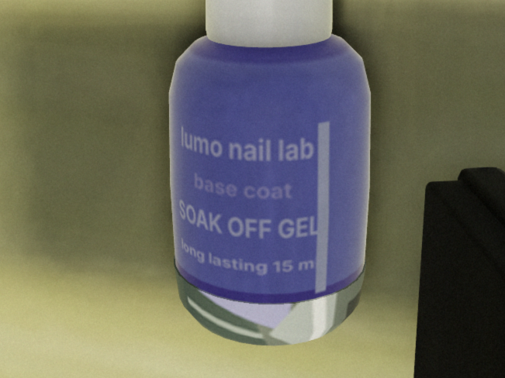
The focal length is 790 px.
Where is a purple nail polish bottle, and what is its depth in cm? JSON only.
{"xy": [233, 183], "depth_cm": 10.2}
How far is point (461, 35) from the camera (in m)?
0.118
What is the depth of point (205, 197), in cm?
10.5
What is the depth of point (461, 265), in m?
0.062
